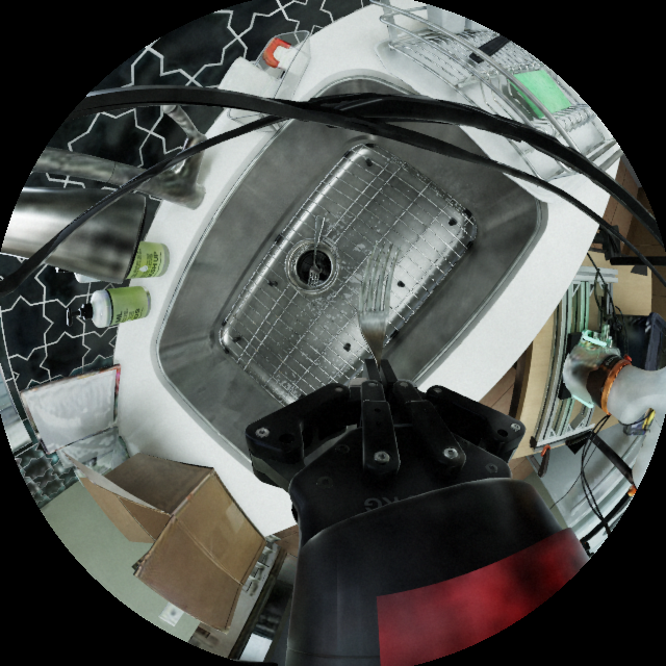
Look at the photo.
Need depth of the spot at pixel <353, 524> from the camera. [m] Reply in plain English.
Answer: It's 0.036 m away.
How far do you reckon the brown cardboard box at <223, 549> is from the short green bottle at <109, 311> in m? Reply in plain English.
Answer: roughly 0.548 m
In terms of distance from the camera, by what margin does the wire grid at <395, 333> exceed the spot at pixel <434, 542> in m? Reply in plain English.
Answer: Just about 0.484 m.
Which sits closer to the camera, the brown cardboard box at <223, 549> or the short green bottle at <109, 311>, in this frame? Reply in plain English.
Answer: Going with the short green bottle.
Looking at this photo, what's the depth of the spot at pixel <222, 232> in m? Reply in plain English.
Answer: 0.368 m, roughly.
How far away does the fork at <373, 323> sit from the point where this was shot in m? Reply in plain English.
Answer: Around 0.157 m.
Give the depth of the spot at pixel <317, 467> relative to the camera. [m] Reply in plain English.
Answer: 0.069 m, roughly.
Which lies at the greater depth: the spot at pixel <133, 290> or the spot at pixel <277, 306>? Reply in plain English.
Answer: The spot at pixel <277, 306> sits farther back.
